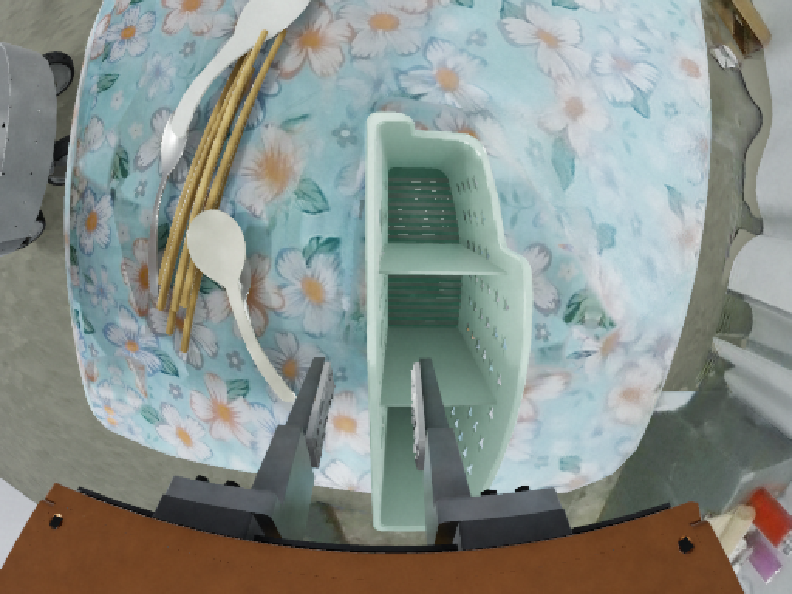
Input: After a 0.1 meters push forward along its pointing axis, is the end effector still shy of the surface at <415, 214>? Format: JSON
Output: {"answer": true}
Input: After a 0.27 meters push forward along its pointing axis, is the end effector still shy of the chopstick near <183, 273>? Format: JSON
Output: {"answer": false}
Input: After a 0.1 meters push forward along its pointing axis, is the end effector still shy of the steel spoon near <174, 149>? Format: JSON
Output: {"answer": true}
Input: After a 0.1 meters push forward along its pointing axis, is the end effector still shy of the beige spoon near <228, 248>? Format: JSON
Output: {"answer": true}
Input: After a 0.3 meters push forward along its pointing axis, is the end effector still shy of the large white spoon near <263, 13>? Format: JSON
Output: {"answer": false}
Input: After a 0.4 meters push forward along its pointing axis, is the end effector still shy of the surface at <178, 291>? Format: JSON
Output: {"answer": false}
